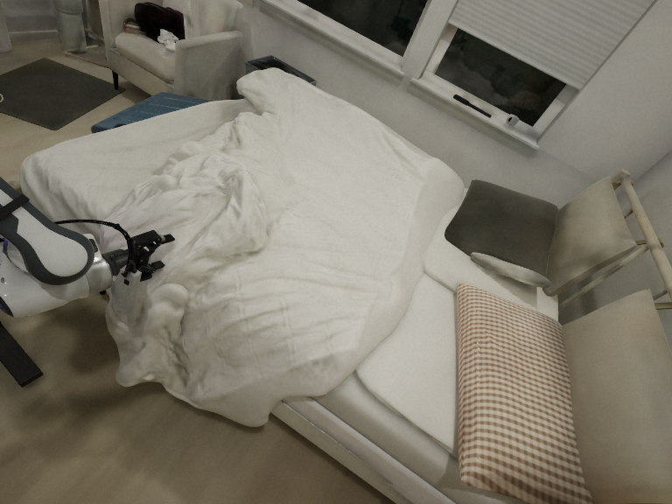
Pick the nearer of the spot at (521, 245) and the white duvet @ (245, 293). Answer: The white duvet @ (245, 293).
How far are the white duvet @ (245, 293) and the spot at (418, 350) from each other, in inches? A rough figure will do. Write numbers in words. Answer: Twenty-three inches.
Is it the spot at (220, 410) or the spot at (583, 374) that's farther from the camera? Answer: The spot at (220, 410).
